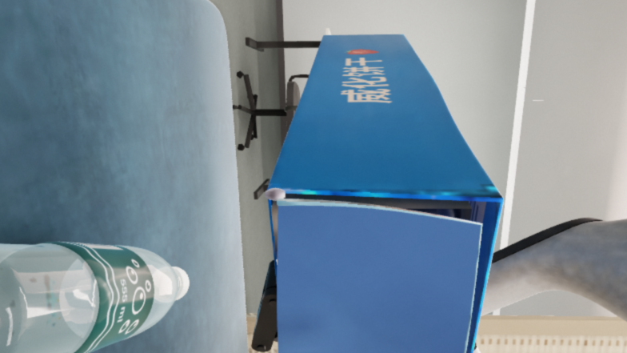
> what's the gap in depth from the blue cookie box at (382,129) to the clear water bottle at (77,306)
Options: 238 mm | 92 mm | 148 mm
92 mm
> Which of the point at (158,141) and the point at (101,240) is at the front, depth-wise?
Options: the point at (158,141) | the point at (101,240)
the point at (101,240)
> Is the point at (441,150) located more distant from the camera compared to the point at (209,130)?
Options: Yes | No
No
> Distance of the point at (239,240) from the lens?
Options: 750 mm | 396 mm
750 mm
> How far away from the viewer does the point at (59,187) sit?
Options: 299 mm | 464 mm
299 mm
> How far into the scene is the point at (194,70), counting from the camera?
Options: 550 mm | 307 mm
550 mm
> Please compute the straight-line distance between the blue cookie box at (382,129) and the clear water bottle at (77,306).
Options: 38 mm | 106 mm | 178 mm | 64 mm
178 mm
